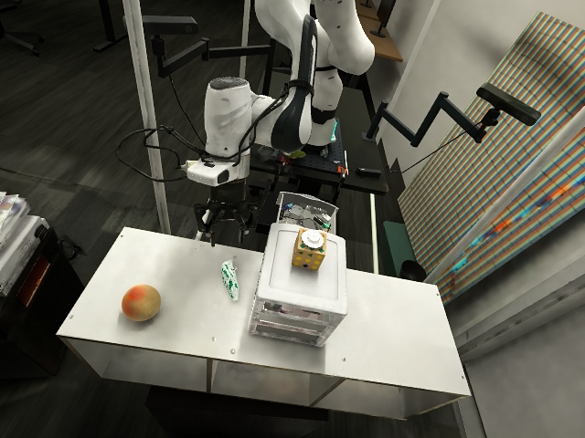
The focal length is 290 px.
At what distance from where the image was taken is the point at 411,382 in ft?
2.21

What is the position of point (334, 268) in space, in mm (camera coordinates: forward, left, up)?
(633, -90, -107)

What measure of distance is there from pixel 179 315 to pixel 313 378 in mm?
457

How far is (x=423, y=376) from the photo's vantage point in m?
0.69

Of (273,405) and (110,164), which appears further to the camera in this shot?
(110,164)

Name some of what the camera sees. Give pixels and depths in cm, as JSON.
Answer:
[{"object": "peach", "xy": [145, 297], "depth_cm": 60.5}, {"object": "white plastic bag", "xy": [230, 280], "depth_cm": 72.2}, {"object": "white carton", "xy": [24, 229], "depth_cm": 96.2}, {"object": "wooden cube", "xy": [307, 258], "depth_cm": 59.0}]

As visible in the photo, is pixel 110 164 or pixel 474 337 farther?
pixel 110 164

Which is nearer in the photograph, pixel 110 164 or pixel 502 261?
pixel 502 261

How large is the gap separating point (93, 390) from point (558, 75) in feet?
7.51

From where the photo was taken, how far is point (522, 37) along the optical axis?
139.2 cm

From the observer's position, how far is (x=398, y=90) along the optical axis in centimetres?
206.2

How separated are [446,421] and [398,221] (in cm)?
134.7

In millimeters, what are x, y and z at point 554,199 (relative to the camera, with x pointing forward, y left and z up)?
(1089, -971, 73)

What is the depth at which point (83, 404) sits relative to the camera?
1.18m

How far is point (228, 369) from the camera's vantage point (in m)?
0.89

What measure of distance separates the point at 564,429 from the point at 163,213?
1.64 metres

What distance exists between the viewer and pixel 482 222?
0.98m

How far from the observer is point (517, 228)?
1206 mm
